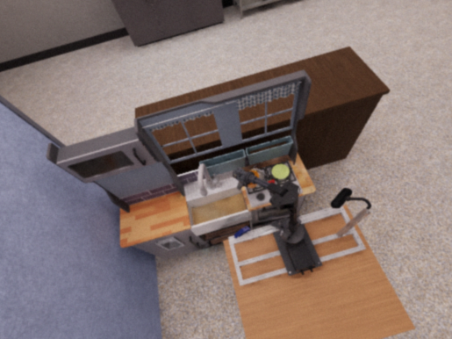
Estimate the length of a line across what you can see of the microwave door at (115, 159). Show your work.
True size ~ 32.3 cm
Opposite edges: (70, 172), (148, 150)
Size in pixels = sqrt((148 - 70)**2 + (172 - 150)**2) = 81 px
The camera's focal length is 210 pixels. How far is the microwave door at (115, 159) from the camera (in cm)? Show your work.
Distance from the camera = focal length * true size / size in pixels = 210 * 32.3 / 81 = 83.7 cm
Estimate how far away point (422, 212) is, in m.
1.537
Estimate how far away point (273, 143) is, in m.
1.138
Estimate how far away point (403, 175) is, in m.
1.680
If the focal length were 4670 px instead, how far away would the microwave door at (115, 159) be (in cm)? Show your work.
Distance from the camera = focal length * true size / size in pixels = 4670 * 32.3 / 81 = 1862.2 cm
